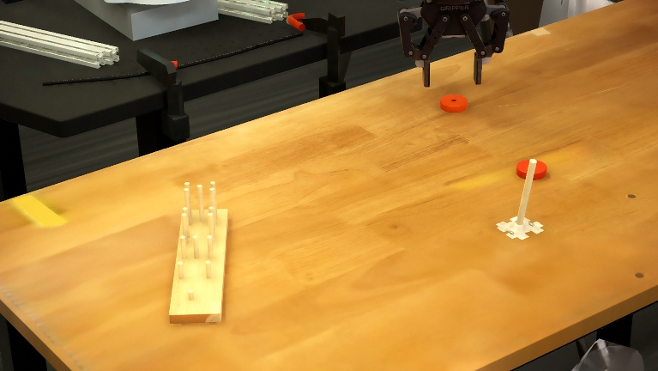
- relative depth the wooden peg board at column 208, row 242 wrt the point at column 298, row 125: -0.32 metres
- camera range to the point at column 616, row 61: 2.00 metres
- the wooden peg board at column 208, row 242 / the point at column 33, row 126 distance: 0.44 metres
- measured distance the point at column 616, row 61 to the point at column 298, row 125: 0.48 metres
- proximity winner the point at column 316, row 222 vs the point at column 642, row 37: the point at column 316, row 222
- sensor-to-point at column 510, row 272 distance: 1.51 metres
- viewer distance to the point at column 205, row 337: 1.42 metres
